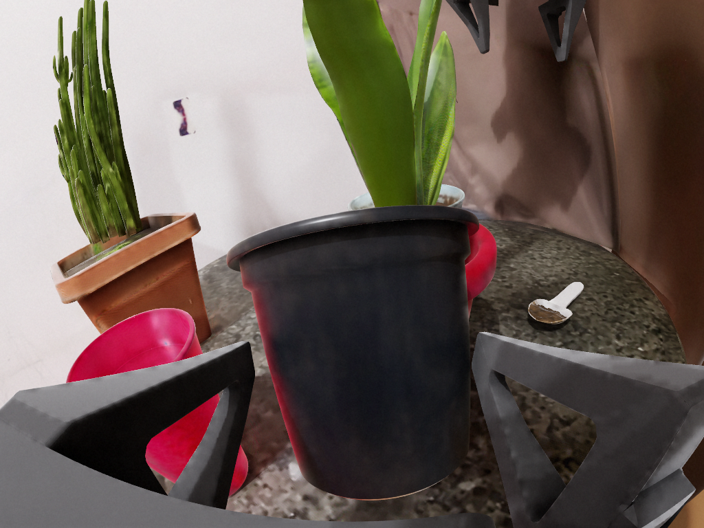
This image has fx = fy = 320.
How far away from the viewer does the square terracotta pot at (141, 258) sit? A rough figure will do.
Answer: ~26 cm
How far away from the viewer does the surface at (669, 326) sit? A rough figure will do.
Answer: ~22 cm
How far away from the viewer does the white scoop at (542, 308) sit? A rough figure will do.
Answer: ~29 cm
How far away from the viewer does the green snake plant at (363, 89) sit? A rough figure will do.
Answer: ~14 cm
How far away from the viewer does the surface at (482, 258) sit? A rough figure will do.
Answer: ~18 cm
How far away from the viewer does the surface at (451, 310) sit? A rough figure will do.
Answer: ~9 cm
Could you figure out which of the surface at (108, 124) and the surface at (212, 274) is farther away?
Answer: the surface at (212, 274)
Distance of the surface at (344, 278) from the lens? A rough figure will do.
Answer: ~8 cm
